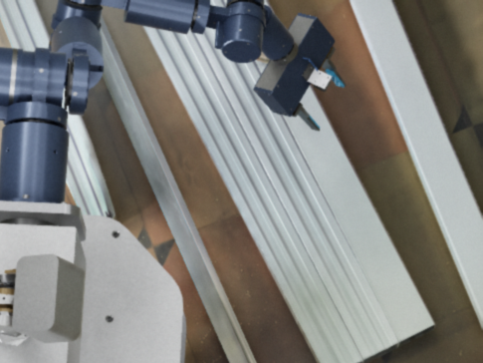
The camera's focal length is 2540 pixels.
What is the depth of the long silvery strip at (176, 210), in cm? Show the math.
Real size ≈ 4.2 cm
Edges: (165, 216), (187, 206)
Size in the image = √((187 − 165)² + (216 − 206)²) = 24 px
Distance = focal length × real size / size in the image = 2540 × 4.2 / 24 = 444.5 cm
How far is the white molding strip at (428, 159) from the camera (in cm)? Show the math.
Real size ≈ 7.8 cm
Edges: (414, 166), (453, 149)
Size in the image = √((453 − 414)² + (166 − 149)²) = 43 px
Distance = focal length × real size / size in the image = 2540 × 7.8 / 43 = 460.7 cm
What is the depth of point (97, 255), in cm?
408.5
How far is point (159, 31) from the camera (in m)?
4.577
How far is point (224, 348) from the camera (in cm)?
442.8
